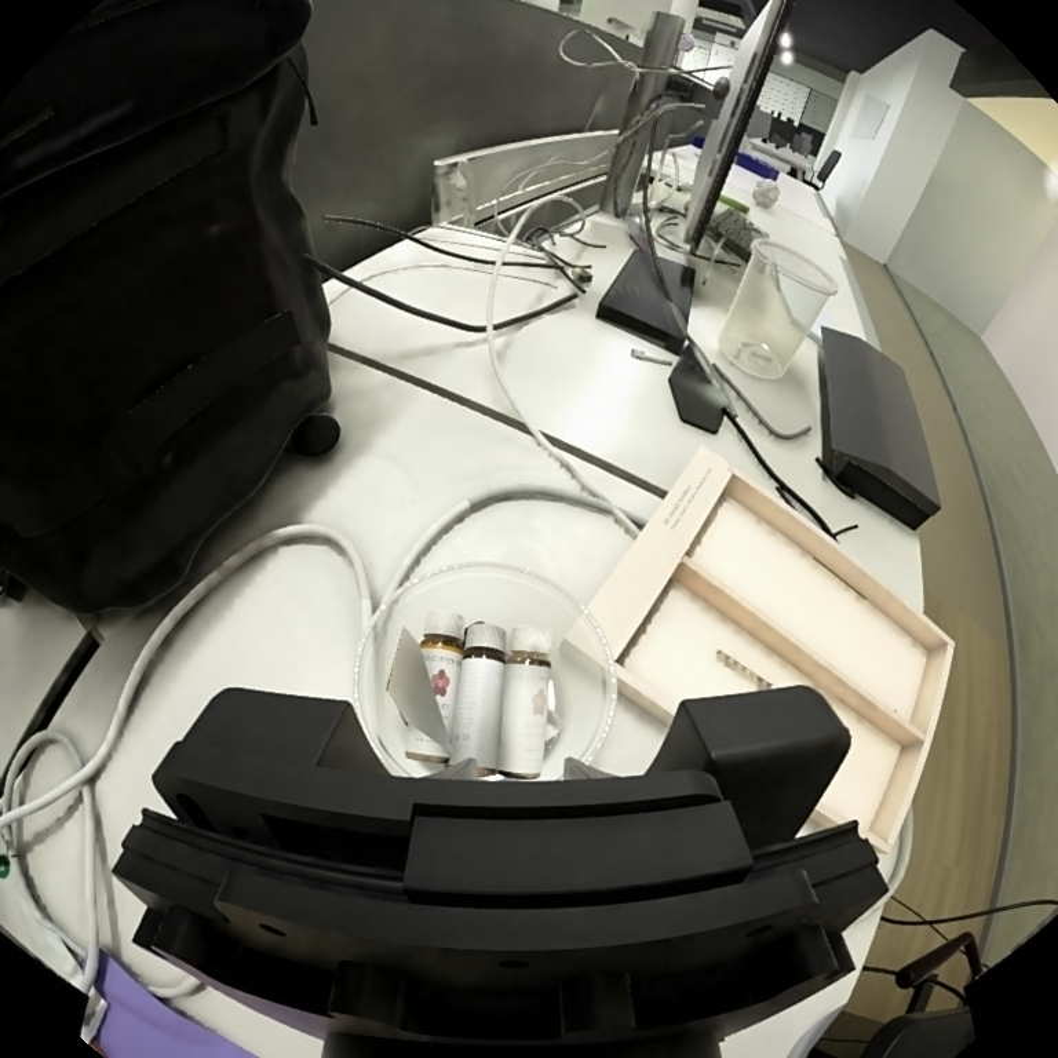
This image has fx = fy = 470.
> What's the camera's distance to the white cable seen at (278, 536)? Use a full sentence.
The camera sees the white cable seen at (278, 536) at a depth of 28.9 centimetres.
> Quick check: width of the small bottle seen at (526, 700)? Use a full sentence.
The span of the small bottle seen at (526, 700) from edge to edge is 2.2 centimetres.
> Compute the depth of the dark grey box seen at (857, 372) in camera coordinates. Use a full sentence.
The dark grey box seen at (857, 372) has a depth from the camera of 45.9 centimetres.
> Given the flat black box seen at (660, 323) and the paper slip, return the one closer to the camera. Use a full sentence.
Of the flat black box seen at (660, 323) and the paper slip, the one in front from the camera's view is the paper slip.
